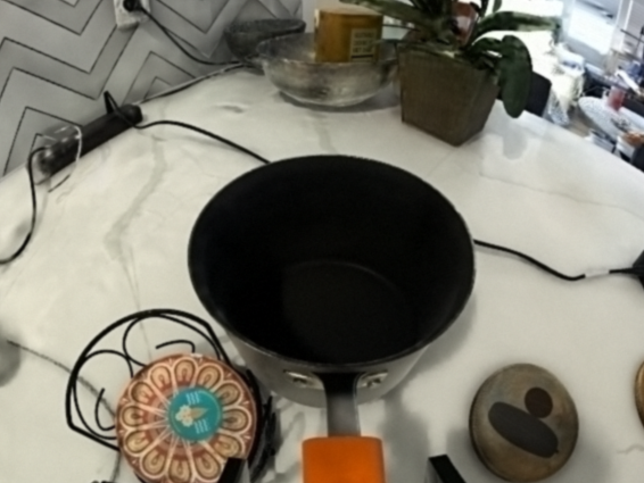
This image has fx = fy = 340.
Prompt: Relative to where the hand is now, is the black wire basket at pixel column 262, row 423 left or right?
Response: To center on the black wire basket at pixel column 262, row 423, the arm must translate left.

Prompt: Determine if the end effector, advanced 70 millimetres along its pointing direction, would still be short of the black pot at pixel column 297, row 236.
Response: Yes.

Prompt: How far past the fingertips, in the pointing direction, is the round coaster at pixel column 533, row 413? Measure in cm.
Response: For the fingertips to be even with the round coaster at pixel column 533, row 413, the arm must advance 9.2 centimetres.

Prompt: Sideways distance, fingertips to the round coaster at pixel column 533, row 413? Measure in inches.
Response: Taken left-right from the claw, the round coaster at pixel column 533, row 413 is located 6.2 inches to the right.

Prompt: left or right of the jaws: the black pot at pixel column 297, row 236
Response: In this image, the black pot at pixel column 297, row 236 sits on the gripper's left.

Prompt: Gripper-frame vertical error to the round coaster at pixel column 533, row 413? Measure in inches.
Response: For the arm to point straight at the round coaster at pixel column 533, row 413, its up/down shift in the end effector's frame is 1.5 inches down.

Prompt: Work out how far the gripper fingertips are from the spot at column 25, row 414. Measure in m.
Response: Measured from the fingertips, the spot at column 25, row 414 is 0.289 metres away.

